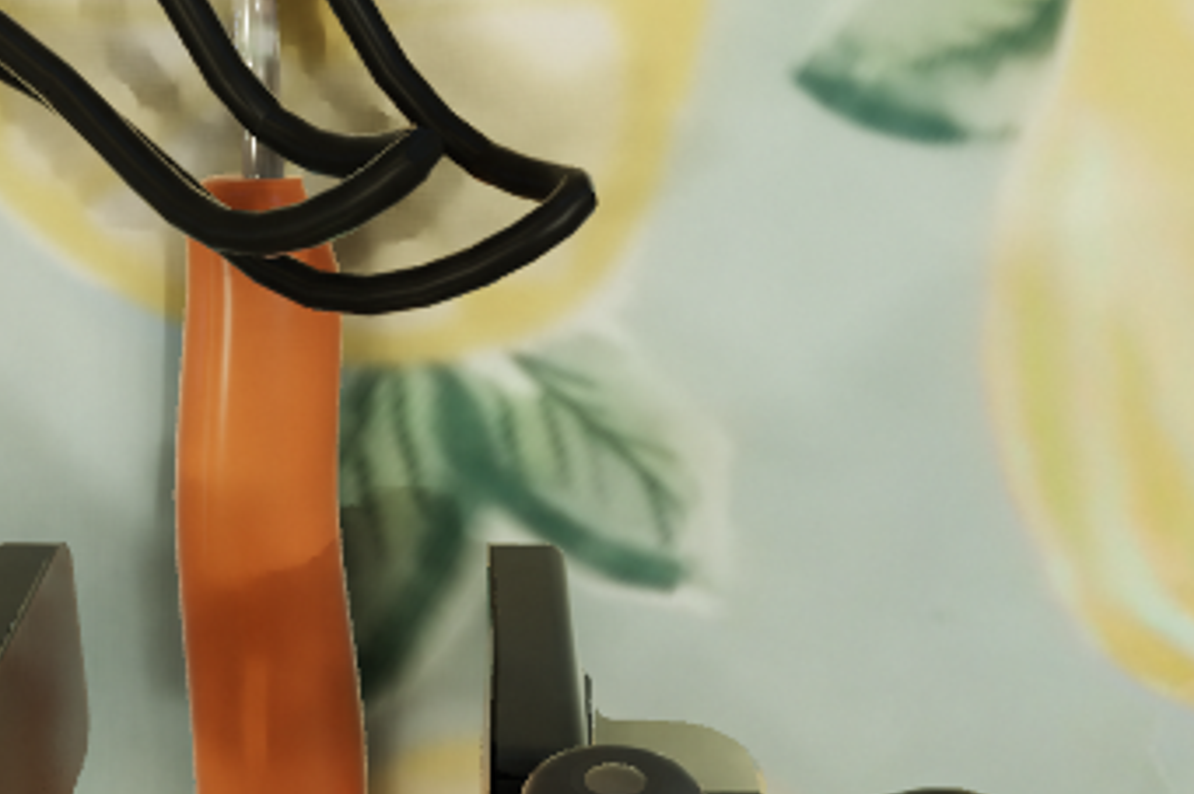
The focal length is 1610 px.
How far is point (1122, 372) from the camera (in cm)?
16.2
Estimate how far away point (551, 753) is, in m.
0.111
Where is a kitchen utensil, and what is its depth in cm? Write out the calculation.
Position in the image: (246, 407)
Edges: (182, 625), (349, 616)
Apparent span = √((349 - 182)² + (625 - 616)²) = 167 px
Physical span ≈ 1.7 cm
Distance from the camera = focal length × physical span / apparent span = 1610 × 1.7 / 167 = 16.4 cm
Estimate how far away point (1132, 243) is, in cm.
15.8
